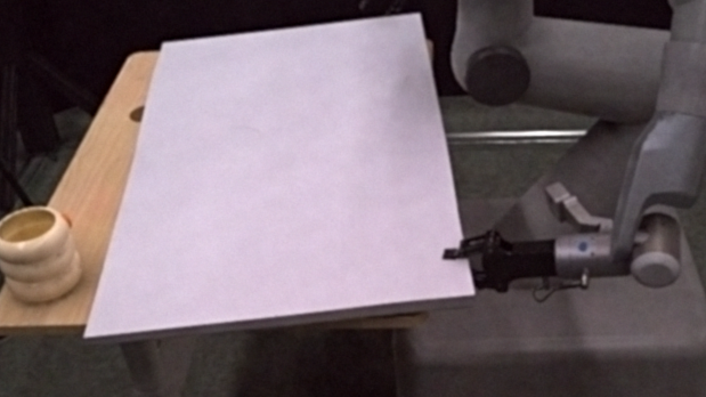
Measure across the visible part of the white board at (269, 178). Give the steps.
Actual size ≈ 49.4 cm
Endpoints: (124, 193), (449, 160)
Apparent size = √((449 - 124)² + (193 - 160)²) = 327 px
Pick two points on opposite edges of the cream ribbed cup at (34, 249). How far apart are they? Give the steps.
Actual size ≈ 13.3 cm
Endpoints: (24, 209), (48, 299)
Apparent size = √((48 - 24)² + (299 - 209)²) = 93 px
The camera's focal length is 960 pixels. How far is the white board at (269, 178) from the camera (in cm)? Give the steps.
Depth = focal length × actual size / apparent size = 960 × 49.4 / 327 = 145.0 cm
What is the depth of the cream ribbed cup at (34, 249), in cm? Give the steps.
Depth = focal length × actual size / apparent size = 960 × 13.3 / 93 = 137.3 cm
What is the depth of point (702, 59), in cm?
109.7
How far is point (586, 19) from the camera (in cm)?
257.4
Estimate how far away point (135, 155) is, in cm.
152.9
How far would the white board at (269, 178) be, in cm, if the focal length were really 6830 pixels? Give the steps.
Depth = focal length × actual size / apparent size = 6830 × 49.4 / 327 = 1031.8 cm
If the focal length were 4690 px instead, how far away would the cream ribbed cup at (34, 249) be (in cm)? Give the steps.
Depth = focal length × actual size / apparent size = 4690 × 13.3 / 93 = 670.7 cm
